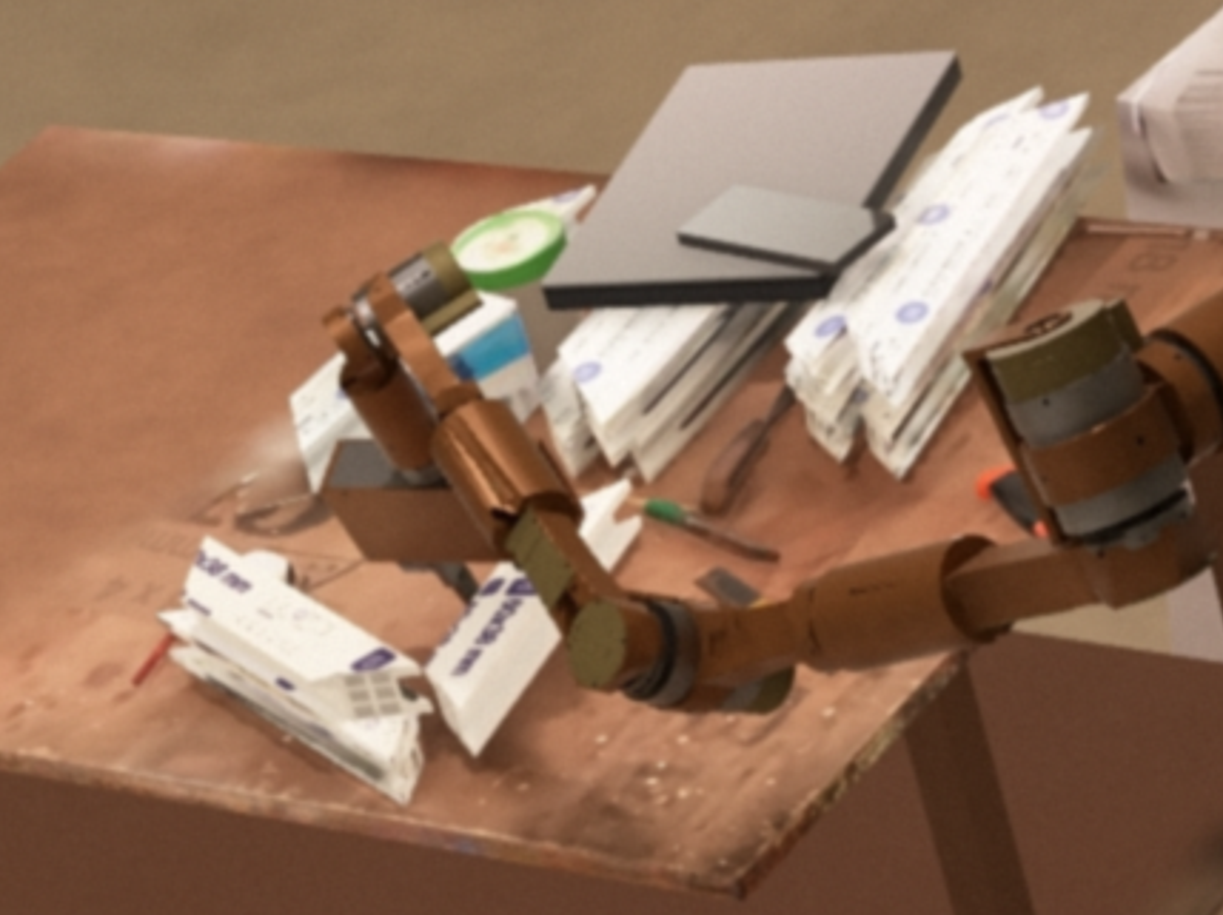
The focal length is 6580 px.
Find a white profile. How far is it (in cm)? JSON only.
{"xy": [477, 705], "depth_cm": 441.3}
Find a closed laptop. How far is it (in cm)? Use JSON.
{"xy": [736, 121], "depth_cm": 488.3}
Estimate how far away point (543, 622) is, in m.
4.494
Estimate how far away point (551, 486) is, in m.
4.142
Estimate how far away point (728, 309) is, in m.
4.760
